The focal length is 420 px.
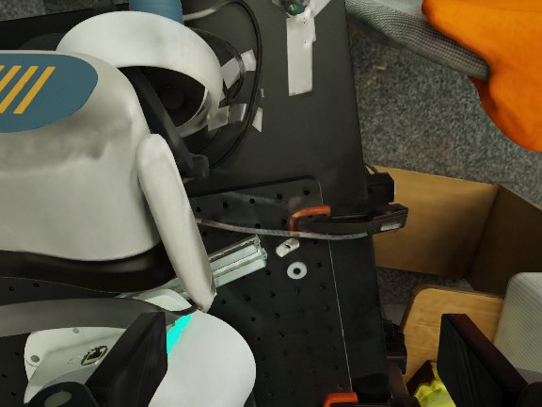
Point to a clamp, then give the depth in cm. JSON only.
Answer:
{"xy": [374, 220], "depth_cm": 35.5}

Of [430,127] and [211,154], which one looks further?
[430,127]

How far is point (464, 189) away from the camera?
1151mm

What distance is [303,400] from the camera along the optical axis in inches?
18.28

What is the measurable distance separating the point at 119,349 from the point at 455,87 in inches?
45.97

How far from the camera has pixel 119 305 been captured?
0.288m

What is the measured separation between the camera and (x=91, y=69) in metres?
0.188

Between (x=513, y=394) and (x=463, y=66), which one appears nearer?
(x=513, y=394)

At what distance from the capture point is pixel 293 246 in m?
0.395

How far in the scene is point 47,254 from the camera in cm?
19.2

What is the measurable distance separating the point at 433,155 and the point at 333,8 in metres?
0.911

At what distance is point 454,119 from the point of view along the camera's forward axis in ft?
3.656

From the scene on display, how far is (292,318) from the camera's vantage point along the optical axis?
0.427 metres

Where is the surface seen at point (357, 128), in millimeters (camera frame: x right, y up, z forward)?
(77, 67, 369)

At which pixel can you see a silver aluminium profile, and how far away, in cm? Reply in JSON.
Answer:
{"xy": [254, 256], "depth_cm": 38.7}

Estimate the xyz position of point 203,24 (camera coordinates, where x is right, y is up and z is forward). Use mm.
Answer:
(-55, 147, 346)

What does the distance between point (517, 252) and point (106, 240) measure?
1.091 metres

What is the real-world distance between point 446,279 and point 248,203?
108.3 centimetres

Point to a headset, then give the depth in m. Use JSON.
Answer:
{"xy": [7, 155], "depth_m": 0.155}

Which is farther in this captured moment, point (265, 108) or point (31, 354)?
point (31, 354)
